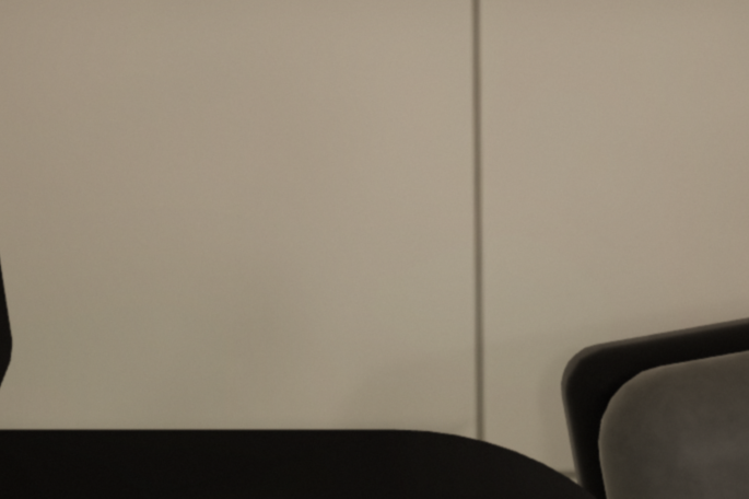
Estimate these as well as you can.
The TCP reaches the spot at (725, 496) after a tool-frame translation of 12.2 centimeters to the right, 25.2 centimeters down and 29.9 centimeters forward.
